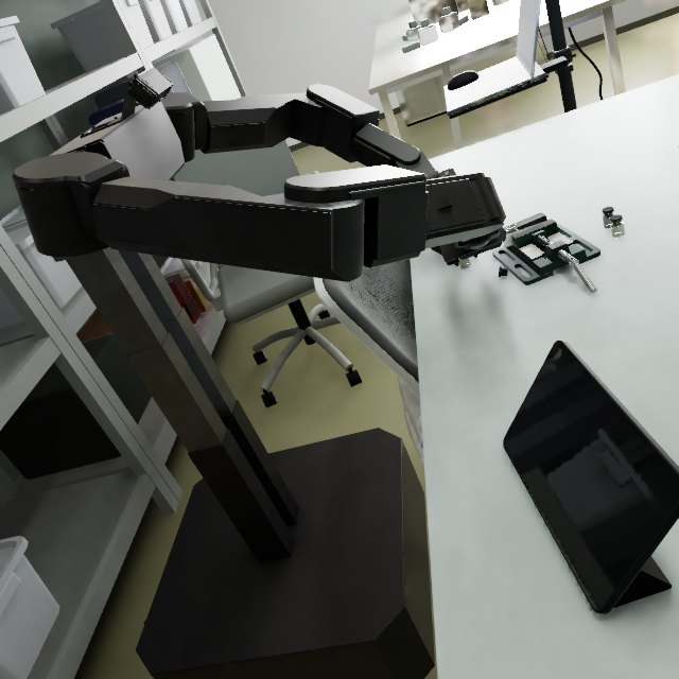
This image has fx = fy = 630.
Prompt: At what distance from the camera does the black screen @ [612, 488] appear, in m?
Response: approximately 0.56 meters

Prompt: how far between point [474, 102] and point [355, 229]
In m, please.
Response: approximately 1.16 meters

Prompt: Estimate the true distance between point [278, 519] and the black bench vise @ [539, 270]. In m, please.
Response: approximately 0.78 meters

Prompt: Let me check the distance from point [575, 173] to the black screen @ [612, 488]. In m, please.
Response: approximately 0.95 meters

